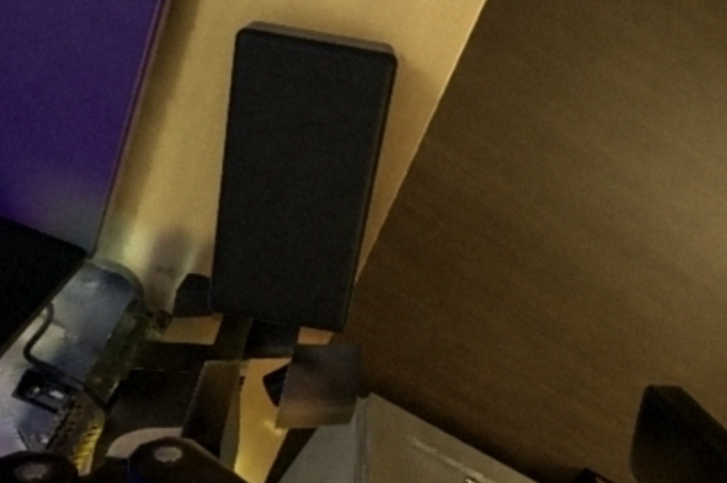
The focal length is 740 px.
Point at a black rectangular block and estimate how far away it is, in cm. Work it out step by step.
Pixel: (306, 139)
Opposite edges: (271, 321), (319, 32)
Size in the image = √((319 - 271)² + (321 - 32)²) = 293 px
Physical size ≈ 14.5 cm
Depth = focal length · physical size / size in the image = 740 · 14.5 / 293 = 36.6 cm
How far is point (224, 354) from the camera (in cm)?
38.5
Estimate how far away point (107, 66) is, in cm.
36.4
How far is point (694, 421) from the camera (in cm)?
13.9
